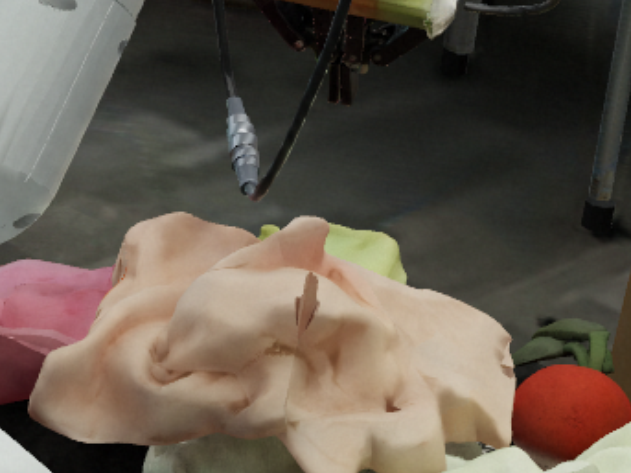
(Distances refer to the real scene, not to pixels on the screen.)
The direct distance between the spot at pixel x=326, y=468 and the spot at pixel x=350, y=448 works out to 0.02 m.
The image puts the spot at pixel x=326, y=468 at a depth of 1.28 m.
The distance from the camera to the spot at pixel x=43, y=46 is 0.75 m.
In this image, the depth of the spot at pixel x=322, y=32 is roughly 1.48 m.
Relative to the camera, the spot at pixel x=541, y=402 sits at a depth of 1.45 m.
The real-world distance between the spot at pixel x=43, y=46 and the spot at pixel x=322, y=32 is approximately 0.74 m.
A straight line from the spot at pixel x=541, y=402 to the spot at pixel x=78, y=289 would be 0.33 m long.
Ranking the spot at pixel x=229, y=356 and the spot at pixel x=78, y=289 by depth, the farther comes out as the spot at pixel x=78, y=289.
